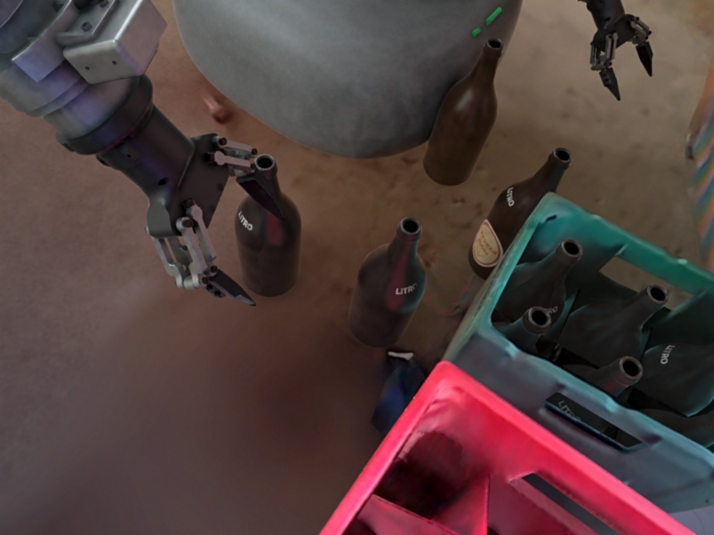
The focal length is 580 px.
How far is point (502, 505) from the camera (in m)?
0.67
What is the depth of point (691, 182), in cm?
90.0
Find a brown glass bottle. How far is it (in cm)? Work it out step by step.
Pixel: (471, 94)
Edge pixels: (443, 100), (494, 123)
Size in the image = √((494 - 443)² + (123 - 100)²) = 56 px
Real size ≈ 8.8 cm
Distance from the camera = focal length × real size / size in the image = 580 × 8.8 / 56 = 91.1 cm
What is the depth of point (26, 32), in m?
0.32
